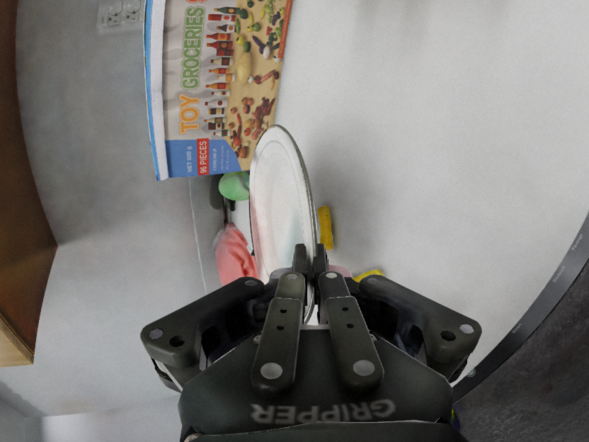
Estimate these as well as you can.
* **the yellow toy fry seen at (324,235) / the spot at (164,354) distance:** 0.241 m
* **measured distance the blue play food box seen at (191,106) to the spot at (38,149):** 0.433 m
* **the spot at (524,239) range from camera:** 0.119 m
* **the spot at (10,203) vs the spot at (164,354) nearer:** the spot at (164,354)
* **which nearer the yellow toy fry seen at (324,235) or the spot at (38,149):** the yellow toy fry seen at (324,235)
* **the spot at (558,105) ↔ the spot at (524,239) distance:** 0.082 m
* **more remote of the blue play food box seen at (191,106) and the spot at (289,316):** the blue play food box seen at (191,106)
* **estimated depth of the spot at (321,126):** 0.280 m
